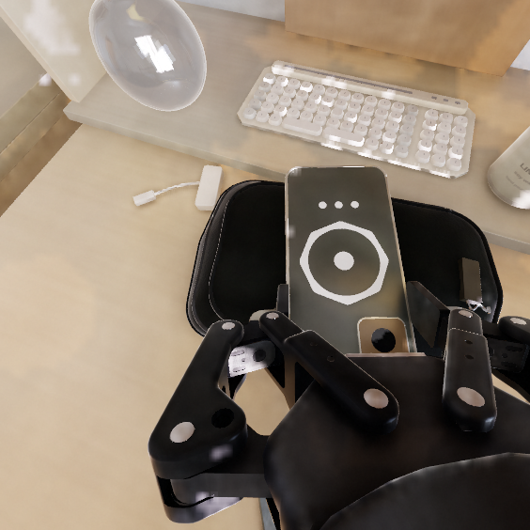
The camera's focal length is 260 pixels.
Q1. Shift the hand to face the white adapter located at (203, 202): how much over and up or down in mm? Leave out the unit. Positive means right and up.
A1. (-130, 40)

Q2. From where the fingers are now, what move reaches the white keyboard located at (420, 133)? Give all three directions. Give it in mm. Leave out the unit. Positive means right and up and forward.
A2. (122, 115, 190)

Q3. Could you work out how far sideways the hand needs to shift to line up with the clear glass bulb located at (134, 54) in mm? Leave out the unit. Use signs: + is right.
A3. -188

Q4. The candle jar located at (526, 163): left or right of the hand?
A4. right

Q5. how much further does the gripper need to advance to be level with the white adapter located at (203, 202)
Give it in mm. Leave out the unit.
A5. 143

Q6. If we only count the gripper's forward direction, how far is the candle jar located at (526, 163) from the fingertips in mm? Leave out the unit.
A6. 103

